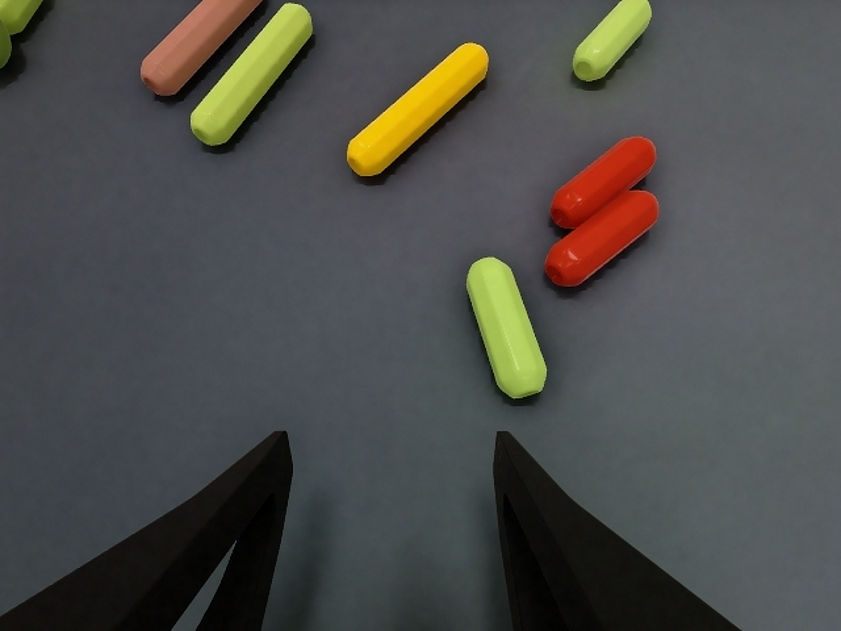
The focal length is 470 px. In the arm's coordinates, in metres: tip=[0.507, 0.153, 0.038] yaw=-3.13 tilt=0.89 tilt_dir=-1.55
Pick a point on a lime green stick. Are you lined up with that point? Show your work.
Lime green stick: at (482, 280)
Where the gripper would land, going straight down: (402, 466)
Error right in the picture ≈ 0.031 m
Error up in the picture ≈ 0.066 m
Picture right, in the arm's axes = (cos(yaw), sin(yaw)) = (cos(-3.13), sin(-3.13)) = (-1.000, -0.012)
Picture up, in the arm's axes = (-sin(yaw), cos(yaw)) = (0.012, -1.000)
Move = error right · picture right + error up · picture up = 0.031 · (-1.000, -0.012) + 0.066 · (0.012, -1.000) = (-0.030, -0.066) m
New position = tip + move = (0.507, 0.153) + (-0.030, -0.066) = (0.477, 0.087) m
Distance to move = √((-0.030)² + (-0.066)²) = 0.072 m
Lined up (within 0.02 m)? 0.072 ≥ 0.02, so no
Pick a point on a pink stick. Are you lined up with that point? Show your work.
Pink stick: at (193, 28)
Where the gripper would land, going straight down: (402, 466)
Error right in the picture ≈ -0.104 m
Error up in the picture ≈ 0.202 m
Picture right, in the arm's axes = (cos(yaw), sin(yaw)) = (cos(-3.13), sin(-3.13)) = (-1.000, -0.012)
Picture up, in the arm's axes = (-sin(yaw), cos(yaw)) = (0.012, -1.000)
Move = error right · picture right + error up · picture up = -0.104 · (-1.000, -0.012) + 0.202 · (0.012, -1.000) = (0.106, -0.201) m
New position = tip + move = (0.507, 0.153) + (0.106, -0.201) = (0.613, -0.048) m
Distance to move = √(0.106² + (-0.201)²) = 0.227 m
Lined up (within 0.02 m)? 0.227 ≥ 0.02, so no
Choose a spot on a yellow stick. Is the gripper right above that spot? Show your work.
Yellow stick: at (457, 78)
Where the gripper would land, going straight down: (402, 466)
Error right in the picture ≈ 0.024 m
Error up in the picture ≈ 0.171 m
Picture right, in the arm's axes = (cos(yaw), sin(yaw)) = (cos(-3.13), sin(-3.13)) = (-1.000, -0.012)
Picture up, in the arm's axes = (-sin(yaw), cos(yaw)) = (0.012, -1.000)
Move = error right · picture right + error up · picture up = 0.024 · (-1.000, -0.012) + 0.171 · (0.012, -1.000) = (-0.022, -0.171) m
New position = tip + move = (0.507, 0.153) + (-0.022, -0.171) = (0.485, -0.018) m
Distance to move = √((-0.022)² + (-0.171)²) = 0.172 m
Lined up (within 0.02 m)? 0.172 ≥ 0.02, so no
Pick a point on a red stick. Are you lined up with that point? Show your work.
Red stick: at (628, 151)
Where the gripper would land, going straight down: (402, 466)
Error right in the picture ≈ 0.094 m
Error up in the picture ≈ 0.125 m
Picture right, in the arm's axes = (cos(yaw), sin(yaw)) = (cos(-3.13), sin(-3.13)) = (-1.000, -0.012)
Picture up, in the arm's axes = (-sin(yaw), cos(yaw)) = (0.012, -1.000)
Move = error right · picture right + error up · picture up = 0.094 · (-1.000, -0.012) + 0.125 · (0.012, -1.000) = (-0.092, -0.126) m
New position = tip + move = (0.507, 0.153) + (-0.092, -0.126) = (0.415, 0.027) m
Distance to move = √((-0.092)² + (-0.126)²) = 0.156 m
Lined up (within 0.02 m)? 0.156 ≥ 0.02, so no
